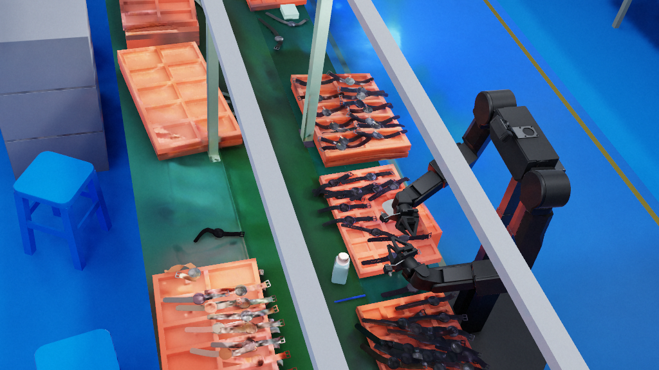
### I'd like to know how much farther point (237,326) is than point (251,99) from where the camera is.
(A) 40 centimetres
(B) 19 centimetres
(A) 40 centimetres

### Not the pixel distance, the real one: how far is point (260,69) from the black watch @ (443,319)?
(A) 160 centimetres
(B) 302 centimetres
(A) 160 centimetres

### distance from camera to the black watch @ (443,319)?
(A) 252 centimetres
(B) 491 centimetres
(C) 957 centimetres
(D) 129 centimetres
(A) 252 centimetres

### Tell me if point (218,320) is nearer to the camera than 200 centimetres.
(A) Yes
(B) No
(B) No

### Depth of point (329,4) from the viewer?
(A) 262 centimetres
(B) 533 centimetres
(A) 262 centimetres

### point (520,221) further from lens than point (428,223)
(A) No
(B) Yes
(A) No

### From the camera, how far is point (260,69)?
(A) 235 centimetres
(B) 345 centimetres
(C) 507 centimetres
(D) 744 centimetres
(B) 345 centimetres

